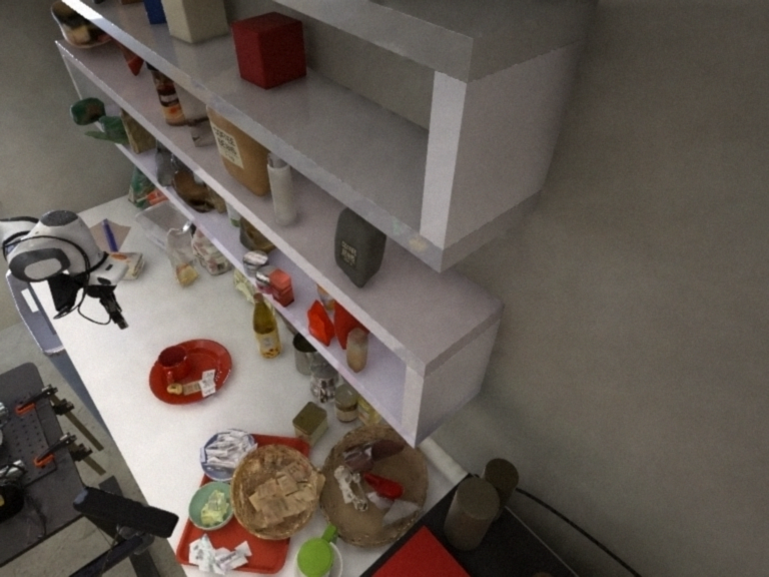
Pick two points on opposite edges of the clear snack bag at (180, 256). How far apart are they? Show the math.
Real span ≈ 23.1 cm
Edges: (177, 229), (185, 287)
Span in the image = sqrt((185 - 177)^2 + (287 - 229)^2) = 59 px
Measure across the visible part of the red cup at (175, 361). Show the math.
Real span ≈ 11.2 cm
Edges: (167, 347), (185, 377)
Span in the image = sqrt((185 - 167)^2 + (377 - 347)^2) = 35 px
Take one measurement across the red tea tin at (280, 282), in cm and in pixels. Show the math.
Real span ≈ 9.3 cm
Edges: (277, 269), (286, 307)
Span in the image = sqrt((286 - 277)^2 + (307 - 269)^2) = 39 px
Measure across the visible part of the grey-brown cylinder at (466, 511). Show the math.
Real span ≈ 6.3 cm
Edges: (451, 504), (490, 523)
Span in the image = sqrt((490 - 451)^2 + (523 - 504)^2) = 43 px
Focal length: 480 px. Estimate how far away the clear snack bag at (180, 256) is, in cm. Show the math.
Depth = focal length * real span / span in the image = 480 * 23.1 / 59 = 187.9 cm
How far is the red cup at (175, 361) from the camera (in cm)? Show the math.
Depth = focal length * real span / span in the image = 480 * 11.2 / 35 = 153.6 cm
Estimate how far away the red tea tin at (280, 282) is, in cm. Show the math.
Depth = focal length * real span / span in the image = 480 * 9.3 / 39 = 114.5 cm
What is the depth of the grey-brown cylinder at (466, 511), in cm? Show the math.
Depth = focal length * real span / span in the image = 480 * 6.3 / 43 = 70.3 cm
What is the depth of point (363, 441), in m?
1.419
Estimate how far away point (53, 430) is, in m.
1.411
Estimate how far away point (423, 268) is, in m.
0.904
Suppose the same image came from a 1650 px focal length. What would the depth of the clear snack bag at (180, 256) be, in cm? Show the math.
Depth = focal length * real span / span in the image = 1650 * 23.1 / 59 = 646.0 cm
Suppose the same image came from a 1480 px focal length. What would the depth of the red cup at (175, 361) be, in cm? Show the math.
Depth = focal length * real span / span in the image = 1480 * 11.2 / 35 = 473.6 cm
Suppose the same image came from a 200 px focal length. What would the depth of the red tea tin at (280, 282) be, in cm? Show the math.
Depth = focal length * real span / span in the image = 200 * 9.3 / 39 = 47.7 cm
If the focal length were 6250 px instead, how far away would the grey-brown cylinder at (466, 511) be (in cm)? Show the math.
Depth = focal length * real span / span in the image = 6250 * 6.3 / 43 = 915.7 cm
